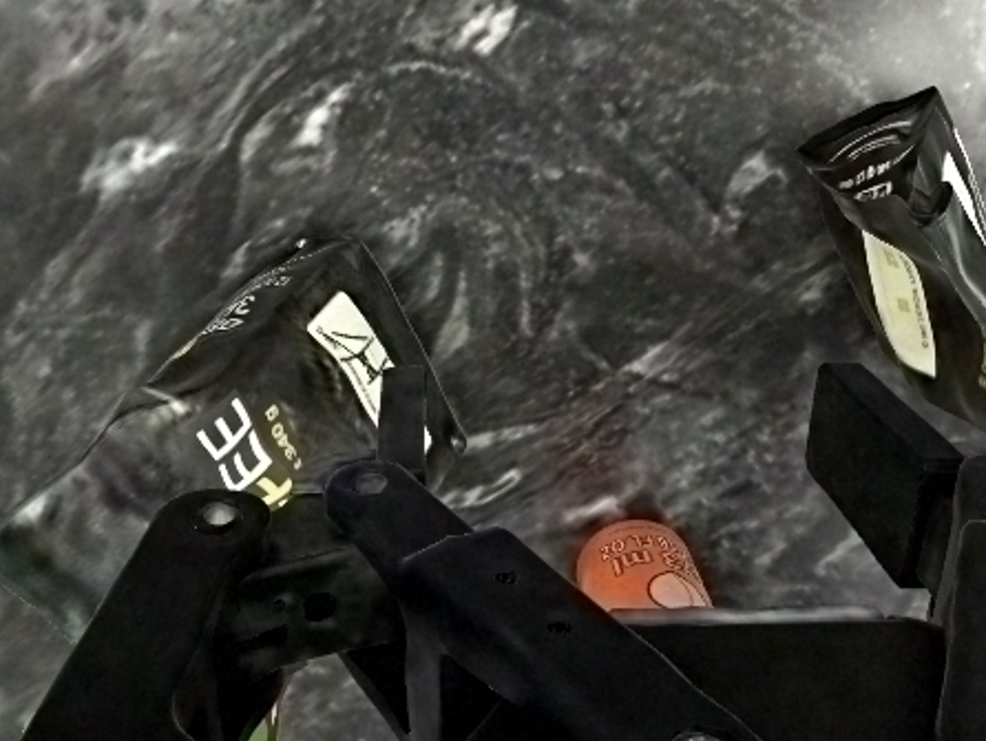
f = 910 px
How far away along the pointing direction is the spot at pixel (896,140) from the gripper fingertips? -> ~26.0 cm.
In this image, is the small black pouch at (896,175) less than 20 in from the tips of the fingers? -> Yes.
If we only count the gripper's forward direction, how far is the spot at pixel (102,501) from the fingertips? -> ~14.4 cm.
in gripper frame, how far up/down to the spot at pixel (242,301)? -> Down 6.3 cm.
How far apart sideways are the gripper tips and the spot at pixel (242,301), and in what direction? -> Left 11.7 cm.
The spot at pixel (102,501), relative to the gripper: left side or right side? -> Left.
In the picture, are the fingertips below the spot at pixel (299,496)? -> No.
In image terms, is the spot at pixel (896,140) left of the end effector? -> No.
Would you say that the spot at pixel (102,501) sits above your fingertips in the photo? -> No.
